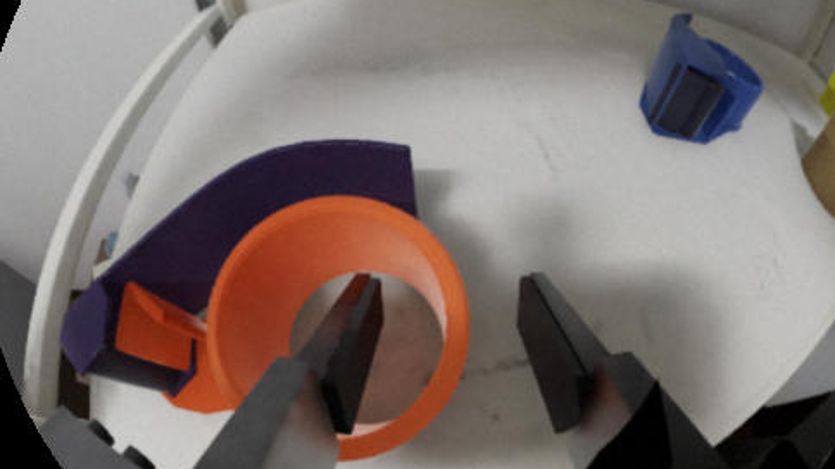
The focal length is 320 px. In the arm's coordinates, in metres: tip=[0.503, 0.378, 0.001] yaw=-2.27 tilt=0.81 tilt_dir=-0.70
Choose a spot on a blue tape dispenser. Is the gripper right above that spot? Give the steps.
Blue tape dispenser: at (678, 106)
Going straight down, the gripper lands at: (447, 326)
Error right in the picture ≈ 0.150 m
Error up in the picture ≈ 0.115 m
Picture right, in the arm's axes = (cos(yaw), sin(yaw)) = (cos(-2.27), sin(-2.27)) = (-0.644, -0.765)
Picture up, in the arm's axes = (-sin(yaw), cos(yaw)) = (0.765, -0.644)
Move = error right × picture right + error up × picture up = 0.150 × (-0.644, -0.765) + 0.115 × (0.765, -0.644) = (-0.009, -0.189) m
Goal = tip + move = (0.503, 0.378) + (-0.009, -0.189) = (0.494, 0.189) m
Length of the move = √((-0.009)² + (-0.189)²) = 0.189 m
Lined up (within 0.02 m)? 0.189 ≥ 0.02, so no
